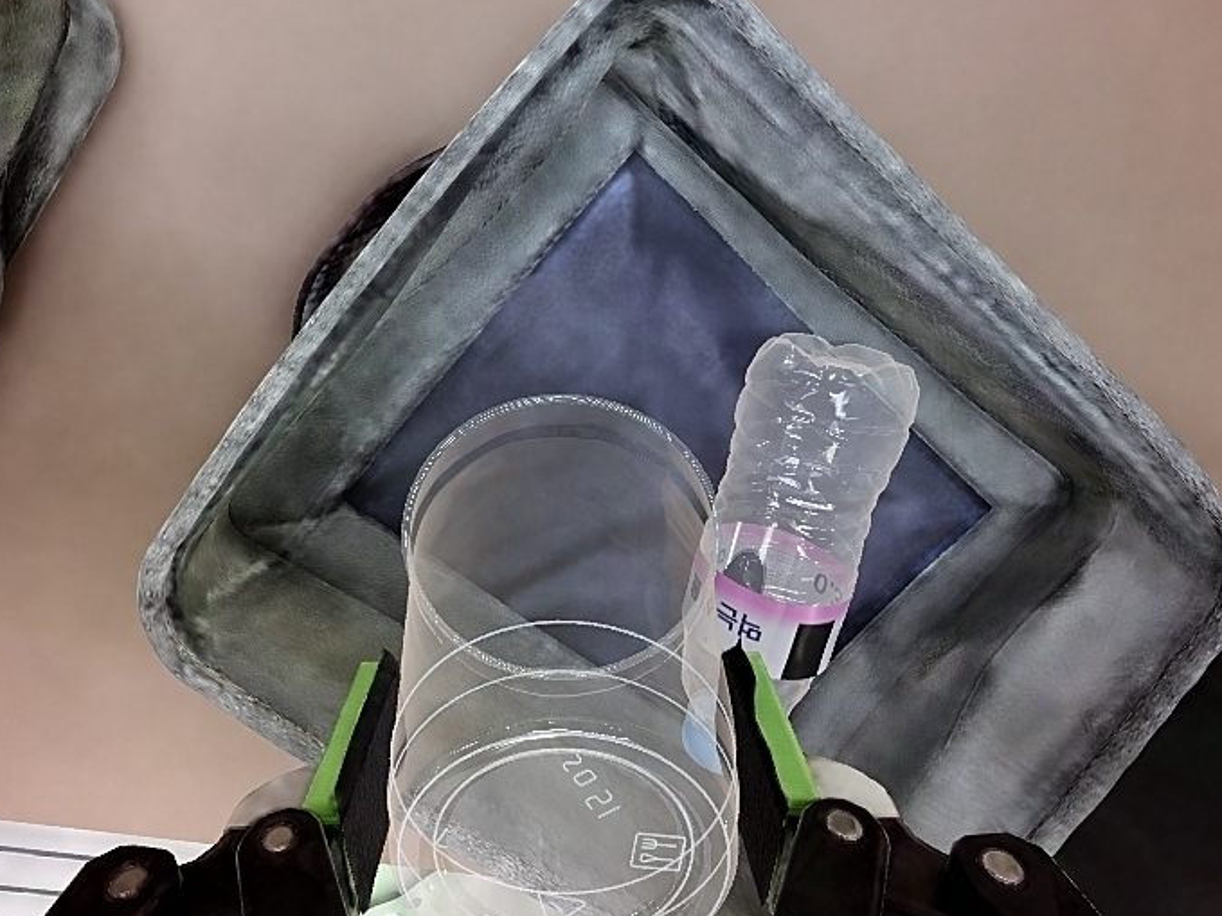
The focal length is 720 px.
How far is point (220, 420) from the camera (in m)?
0.254
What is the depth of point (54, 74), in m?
0.216
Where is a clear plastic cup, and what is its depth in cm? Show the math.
Location: (605, 594)
Opposite edges: (401, 666), (723, 666)
Size in pixels = 723 - 401 = 322 px
Real size ≈ 6.0 cm
Depth = focal length · real size / size in pixels = 720 · 6.0 / 322 = 13.4 cm
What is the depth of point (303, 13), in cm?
22.3
